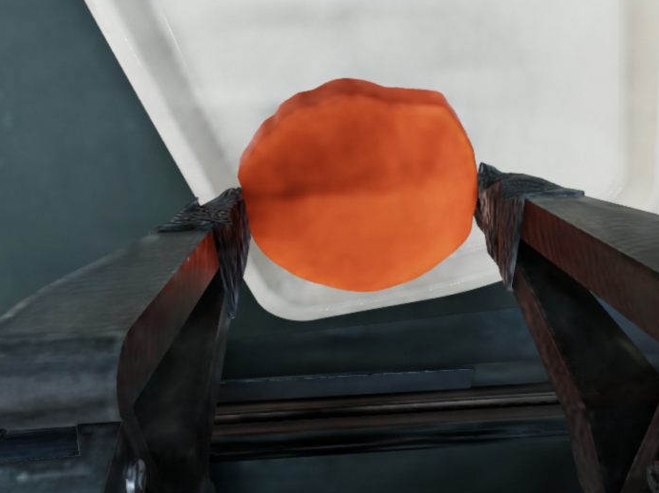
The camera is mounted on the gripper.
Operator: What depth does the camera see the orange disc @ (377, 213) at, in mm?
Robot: 144
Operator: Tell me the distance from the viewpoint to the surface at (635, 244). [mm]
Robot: 90
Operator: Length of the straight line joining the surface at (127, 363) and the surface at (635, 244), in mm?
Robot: 73
